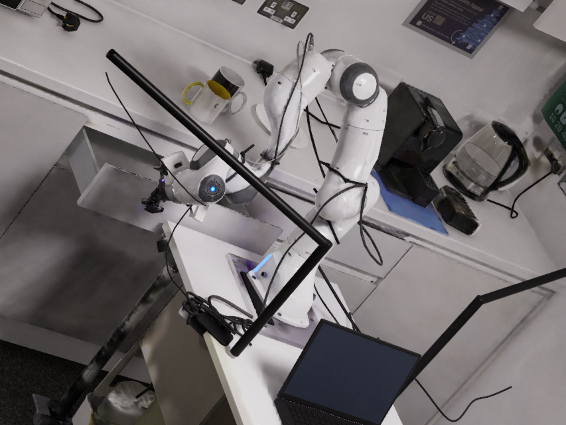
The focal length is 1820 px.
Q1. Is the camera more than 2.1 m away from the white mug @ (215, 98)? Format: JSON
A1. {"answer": true}

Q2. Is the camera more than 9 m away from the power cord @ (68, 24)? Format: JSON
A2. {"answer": false}

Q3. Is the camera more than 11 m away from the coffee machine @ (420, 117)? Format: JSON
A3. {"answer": false}

